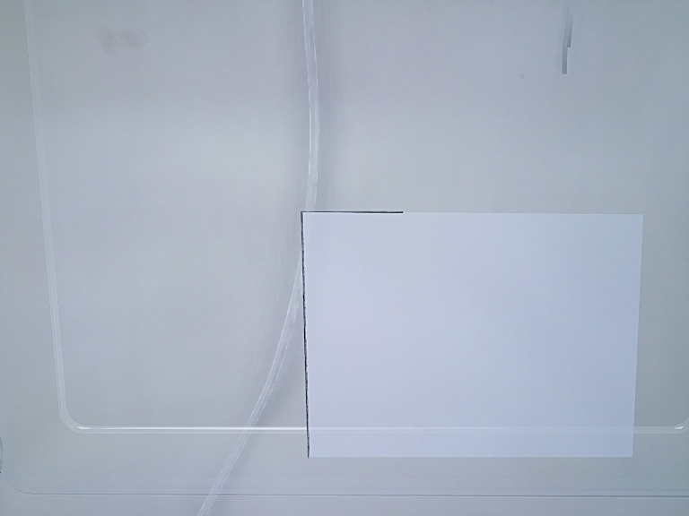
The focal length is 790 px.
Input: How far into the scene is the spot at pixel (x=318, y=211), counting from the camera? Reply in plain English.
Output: That's 0.071 m.
